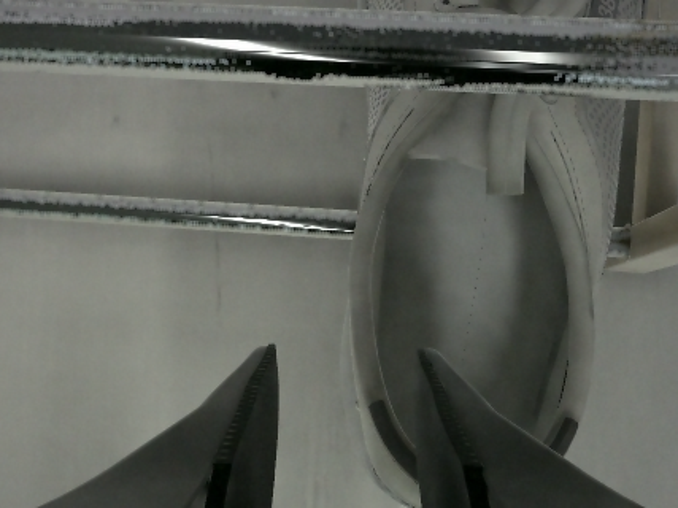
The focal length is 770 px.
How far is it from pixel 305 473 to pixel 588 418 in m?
0.10

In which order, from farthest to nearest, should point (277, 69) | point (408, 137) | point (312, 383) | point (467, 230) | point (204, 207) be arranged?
point (312, 383), point (204, 207), point (467, 230), point (408, 137), point (277, 69)

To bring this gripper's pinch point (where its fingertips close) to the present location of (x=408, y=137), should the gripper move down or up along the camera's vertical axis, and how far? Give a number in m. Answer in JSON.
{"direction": "up", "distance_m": 0.043}

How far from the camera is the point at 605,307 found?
0.28m

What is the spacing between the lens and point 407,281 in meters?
0.23

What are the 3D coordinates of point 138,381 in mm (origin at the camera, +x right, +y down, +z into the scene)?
(-75, 48, 289)

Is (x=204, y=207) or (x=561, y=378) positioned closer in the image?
(x=561, y=378)

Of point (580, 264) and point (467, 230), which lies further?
point (467, 230)

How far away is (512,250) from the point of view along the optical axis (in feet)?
0.75

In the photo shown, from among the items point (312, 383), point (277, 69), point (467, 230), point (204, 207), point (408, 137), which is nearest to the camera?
point (277, 69)

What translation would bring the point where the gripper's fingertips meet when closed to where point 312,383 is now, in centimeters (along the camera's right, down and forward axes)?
(-1.1, 3.1, 14.3)

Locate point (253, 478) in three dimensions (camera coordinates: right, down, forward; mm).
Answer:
(-13, 33, 115)

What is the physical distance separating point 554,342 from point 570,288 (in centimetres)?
4.6

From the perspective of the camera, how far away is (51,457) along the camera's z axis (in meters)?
0.29

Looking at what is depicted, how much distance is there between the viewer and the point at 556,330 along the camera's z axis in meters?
0.23

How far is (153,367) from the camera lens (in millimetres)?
290

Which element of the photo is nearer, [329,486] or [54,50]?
[54,50]

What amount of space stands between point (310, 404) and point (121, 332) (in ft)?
0.25

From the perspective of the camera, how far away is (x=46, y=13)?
0.331 ft

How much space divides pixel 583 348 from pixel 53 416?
0.663 feet

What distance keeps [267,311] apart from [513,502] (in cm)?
21.5

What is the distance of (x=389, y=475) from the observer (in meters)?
0.19

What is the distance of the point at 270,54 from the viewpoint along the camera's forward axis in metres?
0.10

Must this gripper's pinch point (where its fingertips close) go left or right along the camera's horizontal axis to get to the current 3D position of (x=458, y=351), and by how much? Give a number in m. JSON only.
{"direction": "right", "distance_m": 0.034}

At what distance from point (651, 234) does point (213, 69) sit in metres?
0.17

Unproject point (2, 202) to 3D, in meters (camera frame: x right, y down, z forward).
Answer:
(-0.117, -0.018, 0.267)

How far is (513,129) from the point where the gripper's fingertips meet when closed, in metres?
0.07
